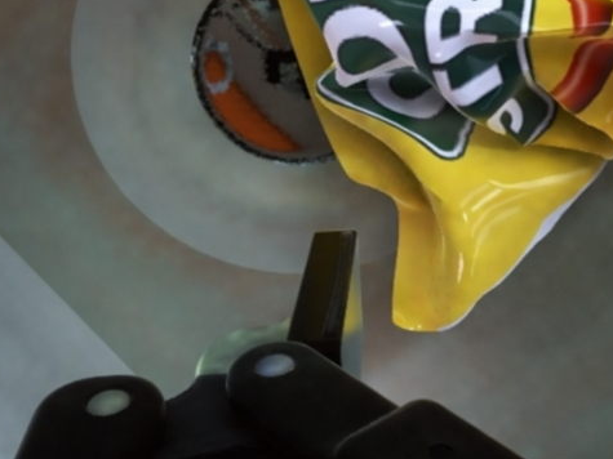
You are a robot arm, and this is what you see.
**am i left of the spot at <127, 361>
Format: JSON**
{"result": false}

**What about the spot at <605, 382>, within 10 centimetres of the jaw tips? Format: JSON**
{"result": true}

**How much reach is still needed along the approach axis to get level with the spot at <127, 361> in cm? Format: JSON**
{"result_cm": 3.5}

